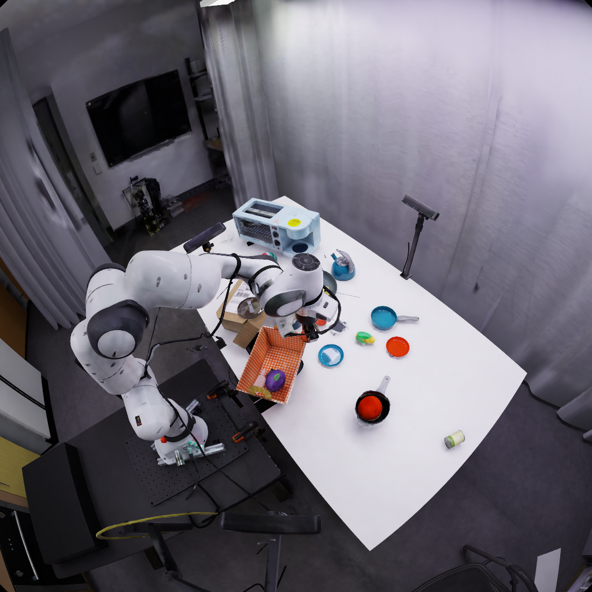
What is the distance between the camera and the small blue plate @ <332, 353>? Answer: 1.087 m
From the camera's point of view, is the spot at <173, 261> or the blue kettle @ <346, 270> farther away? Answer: the blue kettle @ <346, 270>
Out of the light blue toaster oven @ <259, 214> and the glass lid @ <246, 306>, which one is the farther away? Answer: the light blue toaster oven
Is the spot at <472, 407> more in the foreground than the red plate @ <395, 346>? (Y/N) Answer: Y
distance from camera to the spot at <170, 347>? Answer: 2.121 m
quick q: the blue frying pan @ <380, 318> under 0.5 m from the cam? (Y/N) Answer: N
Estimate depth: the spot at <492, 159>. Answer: 1.015 m
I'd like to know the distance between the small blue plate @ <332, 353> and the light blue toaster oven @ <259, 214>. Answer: 0.850 m
